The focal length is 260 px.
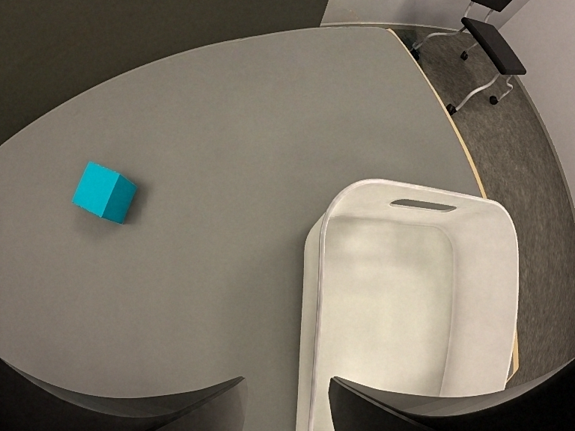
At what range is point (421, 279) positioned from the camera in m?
0.25

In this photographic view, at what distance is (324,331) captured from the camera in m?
0.22

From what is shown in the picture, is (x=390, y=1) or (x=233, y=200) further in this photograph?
(x=390, y=1)

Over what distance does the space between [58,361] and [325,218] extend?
0.32 m

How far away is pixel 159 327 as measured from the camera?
0.20 meters

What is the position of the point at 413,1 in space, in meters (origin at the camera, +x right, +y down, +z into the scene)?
(0.834, -1.414, 1.129)

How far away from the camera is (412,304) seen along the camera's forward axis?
239 mm

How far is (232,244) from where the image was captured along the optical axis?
0.23 m

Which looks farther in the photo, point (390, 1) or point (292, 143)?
point (390, 1)

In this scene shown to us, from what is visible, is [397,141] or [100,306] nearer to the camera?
[100,306]

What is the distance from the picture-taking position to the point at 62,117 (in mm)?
216

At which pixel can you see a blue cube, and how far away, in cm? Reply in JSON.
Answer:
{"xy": [97, 194], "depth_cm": 17.4}

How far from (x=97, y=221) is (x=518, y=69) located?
1.97 m

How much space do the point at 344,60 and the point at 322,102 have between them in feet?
0.27

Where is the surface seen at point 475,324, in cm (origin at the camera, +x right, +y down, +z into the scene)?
(20.4, 11.8, 20.7)

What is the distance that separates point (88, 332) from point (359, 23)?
184.8 centimetres

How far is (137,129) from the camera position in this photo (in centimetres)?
22.9

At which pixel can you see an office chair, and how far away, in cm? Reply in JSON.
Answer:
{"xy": [495, 52], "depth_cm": 88.2}

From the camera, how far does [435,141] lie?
28.6 centimetres
